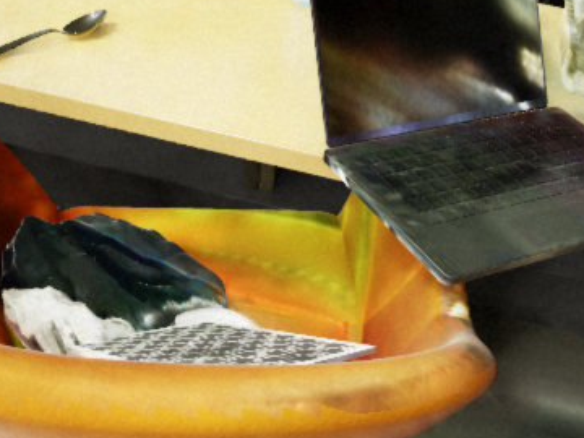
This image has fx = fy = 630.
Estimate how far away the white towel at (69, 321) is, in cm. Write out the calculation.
True span ≈ 14.8 cm
Edge pixels: (5, 314), (134, 330)
Span in pixels = sqrt((134 - 5)^2 + (330 - 314)^2) = 130 px
Distance from the camera = focal length * true span / span in pixels = 630 * 14.8 / 130 = 71.7 cm
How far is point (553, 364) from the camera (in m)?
1.389
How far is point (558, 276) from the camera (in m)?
1.299
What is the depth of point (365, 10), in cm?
63.8
